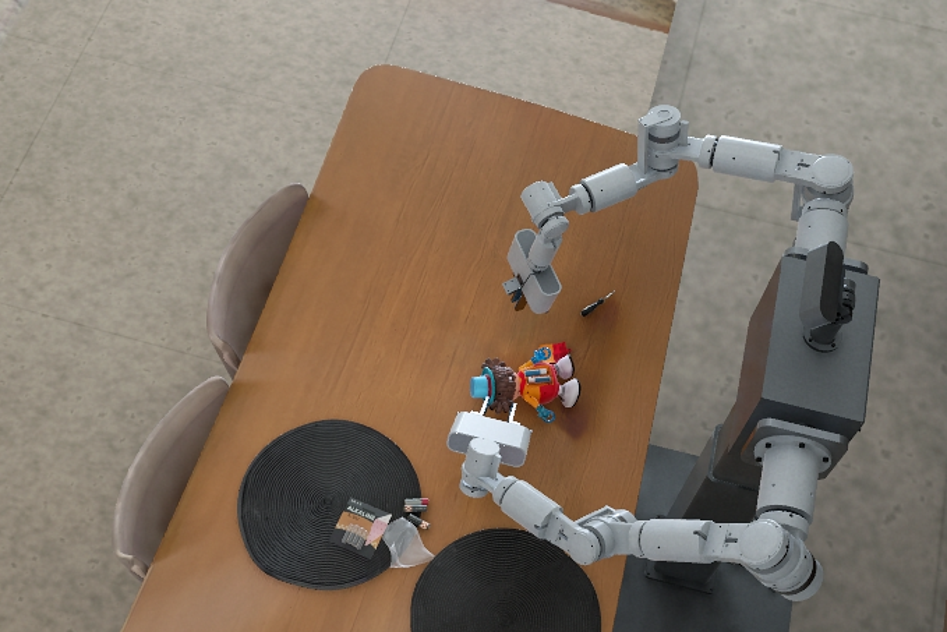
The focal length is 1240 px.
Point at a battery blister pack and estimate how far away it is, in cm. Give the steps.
Position in the image: (363, 528)
Opposite edges: (350, 549), (370, 506)
Size in the image = √((370 - 350)² + (549 - 506)²) = 47 px
Physical size ≈ 10.5 cm
Depth = focal length · physical size / size in the image = 1240 · 10.5 / 47 = 277.0 cm
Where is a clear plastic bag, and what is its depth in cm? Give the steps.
Position in the image: (398, 532)
Opposite edges: (400, 517), (414, 566)
Size in the image = √((414 - 400)² + (566 - 517)²) = 51 px
Physical size ≈ 10.9 cm
Depth = focal length · physical size / size in the image = 1240 · 10.9 / 51 = 265.0 cm
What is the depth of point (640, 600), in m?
3.10
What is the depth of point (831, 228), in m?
2.35
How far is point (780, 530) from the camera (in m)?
2.03
